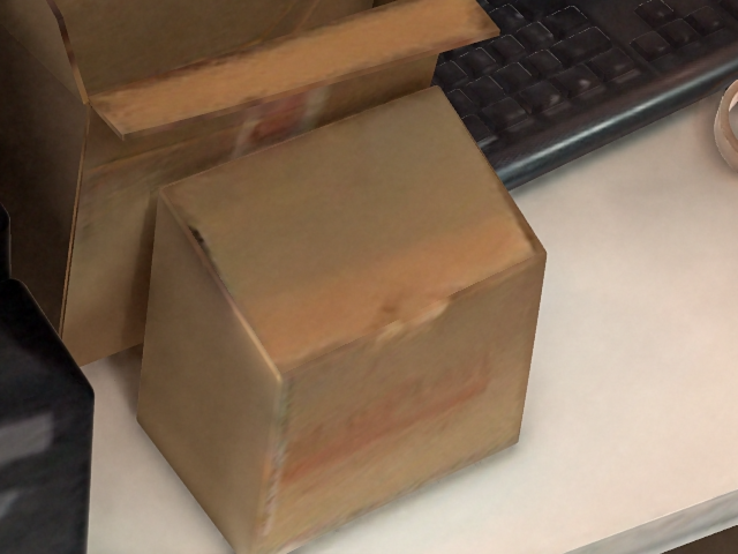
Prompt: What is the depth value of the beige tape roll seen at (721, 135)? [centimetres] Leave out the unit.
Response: 130.7

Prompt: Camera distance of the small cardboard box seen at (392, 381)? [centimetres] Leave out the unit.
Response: 106.4

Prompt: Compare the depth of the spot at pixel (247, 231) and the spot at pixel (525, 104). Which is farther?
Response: spot at pixel (525, 104)

